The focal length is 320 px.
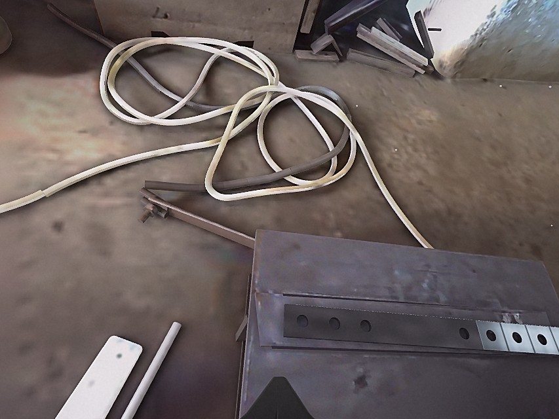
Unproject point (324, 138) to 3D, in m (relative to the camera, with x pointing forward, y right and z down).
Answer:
(0.597, 0.083, -0.132)

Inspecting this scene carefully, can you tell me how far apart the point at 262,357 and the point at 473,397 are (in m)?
0.21

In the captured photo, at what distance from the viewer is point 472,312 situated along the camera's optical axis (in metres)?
0.36

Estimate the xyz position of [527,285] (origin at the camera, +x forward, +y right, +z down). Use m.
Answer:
(0.399, 0.310, 0.095)

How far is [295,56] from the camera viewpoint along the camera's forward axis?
721mm

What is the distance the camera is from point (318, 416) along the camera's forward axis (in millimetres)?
278

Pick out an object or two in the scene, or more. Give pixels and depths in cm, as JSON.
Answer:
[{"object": "flat metal strip", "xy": [317, 319], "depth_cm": 31.2}, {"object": "white flat bar", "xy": [91, 404], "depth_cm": 32.7}, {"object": "brown metal bar", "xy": [153, 207], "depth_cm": 43.9}, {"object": "dark cable", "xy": [295, 168], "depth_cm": 52.2}]

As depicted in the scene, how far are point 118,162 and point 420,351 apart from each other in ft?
1.50

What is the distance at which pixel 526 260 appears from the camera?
421 millimetres

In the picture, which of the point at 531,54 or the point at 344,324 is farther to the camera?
the point at 531,54

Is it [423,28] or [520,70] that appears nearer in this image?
[423,28]

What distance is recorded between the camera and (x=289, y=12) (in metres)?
0.65

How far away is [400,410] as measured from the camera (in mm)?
295

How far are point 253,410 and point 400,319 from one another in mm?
296

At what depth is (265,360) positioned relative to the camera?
0.960 ft

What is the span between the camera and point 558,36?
77.5 cm

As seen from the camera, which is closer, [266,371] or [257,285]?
[266,371]

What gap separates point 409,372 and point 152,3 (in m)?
0.69
